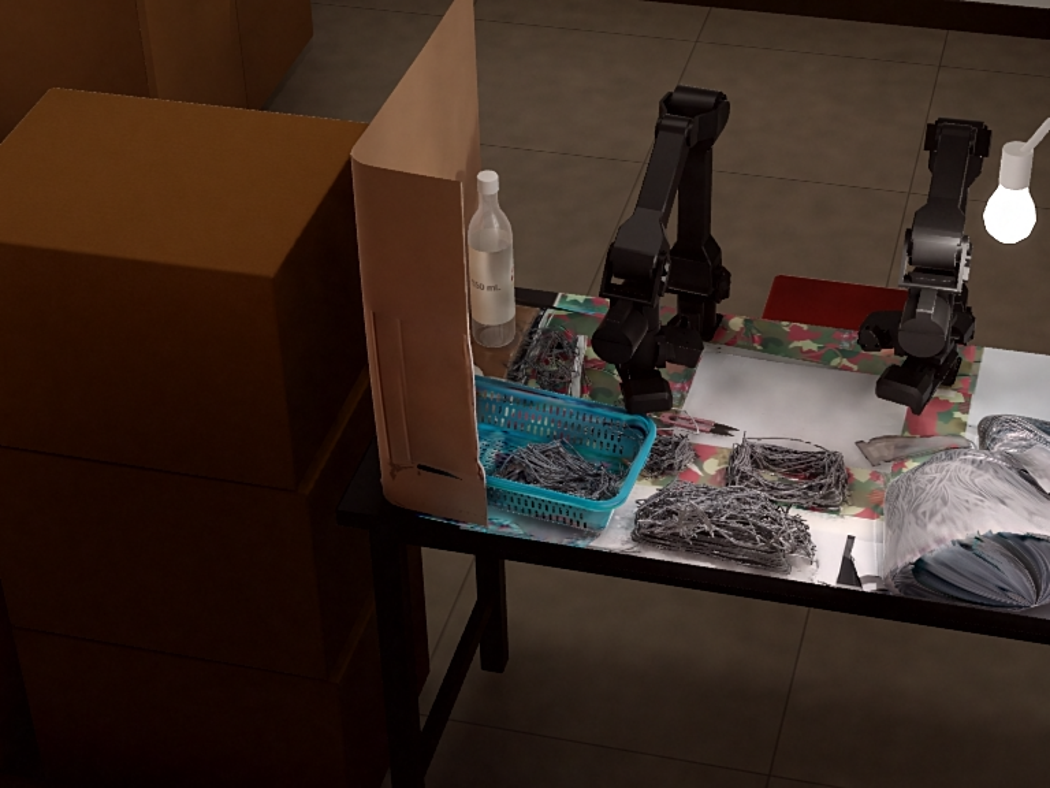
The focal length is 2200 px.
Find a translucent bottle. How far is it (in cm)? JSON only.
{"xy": [487, 319], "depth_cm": 310.8}
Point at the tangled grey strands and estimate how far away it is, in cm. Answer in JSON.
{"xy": [569, 349], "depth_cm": 313.9}
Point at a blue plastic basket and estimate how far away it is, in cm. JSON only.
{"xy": [644, 427], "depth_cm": 290.8}
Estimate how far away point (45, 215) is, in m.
2.89
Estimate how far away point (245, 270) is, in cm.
277.7
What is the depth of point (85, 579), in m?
3.19
